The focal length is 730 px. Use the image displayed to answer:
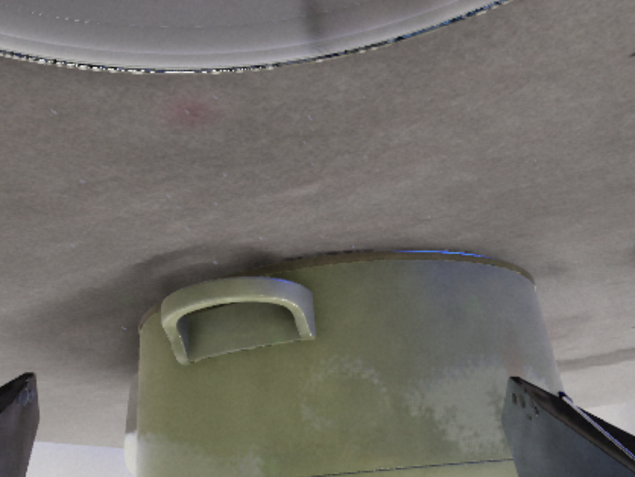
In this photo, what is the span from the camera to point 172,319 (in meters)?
0.335

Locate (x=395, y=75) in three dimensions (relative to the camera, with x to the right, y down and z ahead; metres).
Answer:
(0.023, -0.048, 0.220)

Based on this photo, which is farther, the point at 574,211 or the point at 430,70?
the point at 574,211

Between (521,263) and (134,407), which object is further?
(134,407)

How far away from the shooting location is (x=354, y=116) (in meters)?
0.239

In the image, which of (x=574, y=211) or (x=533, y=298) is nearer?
(x=574, y=211)

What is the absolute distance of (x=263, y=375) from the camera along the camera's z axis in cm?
33.3

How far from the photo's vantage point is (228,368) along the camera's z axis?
1.122 feet

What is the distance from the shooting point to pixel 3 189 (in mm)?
255

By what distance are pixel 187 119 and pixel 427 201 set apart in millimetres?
119

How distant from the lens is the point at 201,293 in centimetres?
31.9

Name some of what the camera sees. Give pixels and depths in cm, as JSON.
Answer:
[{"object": "green pot", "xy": [379, 362], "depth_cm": 32.9}]

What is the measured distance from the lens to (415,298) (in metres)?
0.345

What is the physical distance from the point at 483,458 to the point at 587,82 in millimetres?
168

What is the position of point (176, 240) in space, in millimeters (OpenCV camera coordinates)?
(-61, 1, 317)

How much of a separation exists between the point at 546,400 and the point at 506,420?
14mm

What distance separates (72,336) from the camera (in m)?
0.436

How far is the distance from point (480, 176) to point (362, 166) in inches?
2.03
